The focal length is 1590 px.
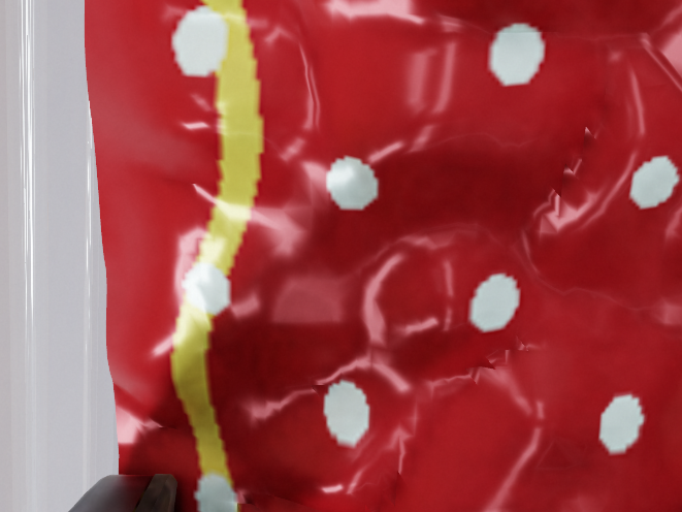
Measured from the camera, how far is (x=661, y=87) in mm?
86

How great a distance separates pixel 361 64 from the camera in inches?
3.27

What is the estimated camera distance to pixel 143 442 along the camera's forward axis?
0.097 m

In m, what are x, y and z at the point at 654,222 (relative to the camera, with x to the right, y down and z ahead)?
(0.017, -0.002, 0.088)

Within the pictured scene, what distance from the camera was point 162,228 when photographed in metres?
0.088

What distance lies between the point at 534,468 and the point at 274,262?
0.061ft

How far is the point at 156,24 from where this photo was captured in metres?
0.084

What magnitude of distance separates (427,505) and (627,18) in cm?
2.9

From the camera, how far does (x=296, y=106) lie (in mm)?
84

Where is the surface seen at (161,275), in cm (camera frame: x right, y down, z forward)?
(-1.0, 0.1, 8.9)

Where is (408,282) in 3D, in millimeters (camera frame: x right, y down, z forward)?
(4, 1, 87)

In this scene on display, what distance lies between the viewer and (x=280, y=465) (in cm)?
9.2

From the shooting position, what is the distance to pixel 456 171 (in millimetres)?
84

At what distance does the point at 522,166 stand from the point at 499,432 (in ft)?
0.050

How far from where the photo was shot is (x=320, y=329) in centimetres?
8.9

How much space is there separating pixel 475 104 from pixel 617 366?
19 mm
